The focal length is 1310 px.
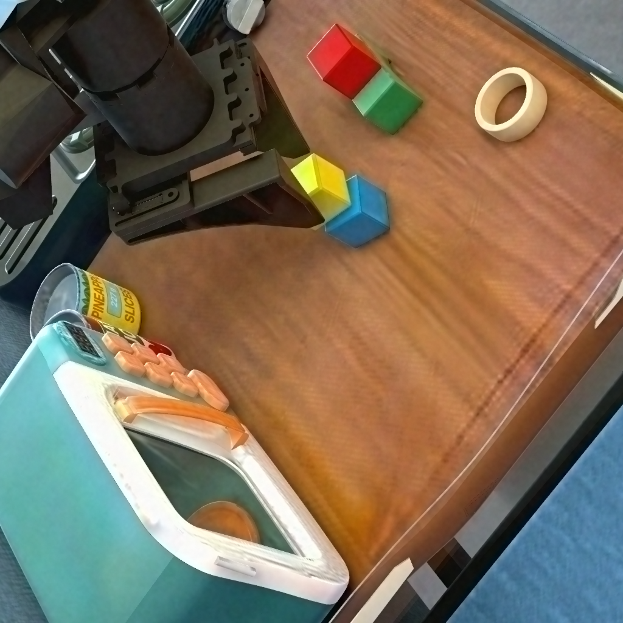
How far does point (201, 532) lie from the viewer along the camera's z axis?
25.62 inches

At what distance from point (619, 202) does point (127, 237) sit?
0.271 m

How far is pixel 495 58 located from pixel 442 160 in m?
0.070

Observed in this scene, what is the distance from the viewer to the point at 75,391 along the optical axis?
71.9 cm

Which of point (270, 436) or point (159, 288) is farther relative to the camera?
point (159, 288)

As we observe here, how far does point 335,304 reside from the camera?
2.711 ft

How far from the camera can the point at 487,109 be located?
77.9 centimetres

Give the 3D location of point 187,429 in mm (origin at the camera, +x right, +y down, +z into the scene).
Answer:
(-74, 70, 782)

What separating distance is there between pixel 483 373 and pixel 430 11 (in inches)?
10.49

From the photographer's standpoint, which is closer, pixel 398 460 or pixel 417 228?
pixel 398 460

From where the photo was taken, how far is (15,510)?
72.3 centimetres

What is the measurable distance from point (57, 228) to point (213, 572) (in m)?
0.435

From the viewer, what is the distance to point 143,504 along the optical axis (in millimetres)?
651

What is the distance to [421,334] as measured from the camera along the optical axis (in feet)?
2.517

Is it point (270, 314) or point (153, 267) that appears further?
point (153, 267)

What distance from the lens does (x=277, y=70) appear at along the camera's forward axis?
0.950m

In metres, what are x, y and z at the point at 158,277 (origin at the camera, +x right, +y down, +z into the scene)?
(-0.113, -0.025, 0.966)
